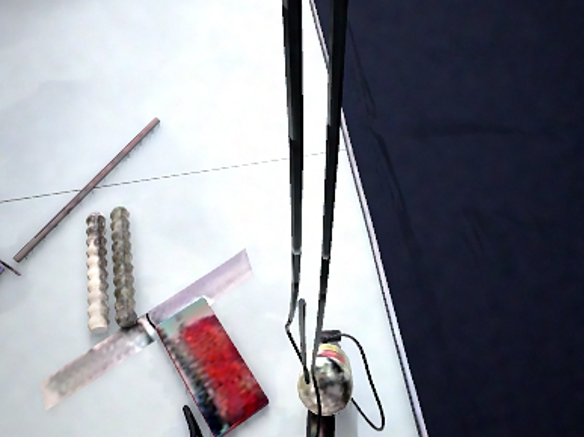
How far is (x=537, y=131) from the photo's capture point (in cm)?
108.3

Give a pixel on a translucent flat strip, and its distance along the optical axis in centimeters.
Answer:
[56,381], 90.8 centimeters

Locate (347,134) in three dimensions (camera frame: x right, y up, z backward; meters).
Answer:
(0.119, 0.178, -1.114)

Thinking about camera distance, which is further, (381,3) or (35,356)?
(381,3)

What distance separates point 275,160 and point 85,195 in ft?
1.301

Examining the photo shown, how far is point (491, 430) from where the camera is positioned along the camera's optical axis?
797 mm

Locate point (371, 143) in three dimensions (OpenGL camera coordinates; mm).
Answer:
(167, 156, -1094)

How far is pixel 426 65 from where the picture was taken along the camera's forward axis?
120.4 centimetres

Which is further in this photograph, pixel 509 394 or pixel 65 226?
pixel 65 226

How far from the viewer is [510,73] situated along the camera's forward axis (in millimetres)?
1175

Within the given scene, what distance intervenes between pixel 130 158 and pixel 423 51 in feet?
2.346

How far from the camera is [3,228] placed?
108.0 cm

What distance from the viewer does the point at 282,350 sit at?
0.912m

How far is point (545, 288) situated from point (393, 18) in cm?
75.7

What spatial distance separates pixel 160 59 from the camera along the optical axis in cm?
131.2

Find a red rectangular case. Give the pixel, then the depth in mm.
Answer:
(215,397), 857 mm

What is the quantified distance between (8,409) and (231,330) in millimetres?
378

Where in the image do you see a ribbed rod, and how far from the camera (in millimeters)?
(124, 256), 990 millimeters

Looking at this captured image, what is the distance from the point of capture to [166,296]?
979mm

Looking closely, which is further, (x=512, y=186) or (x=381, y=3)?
(x=381, y=3)
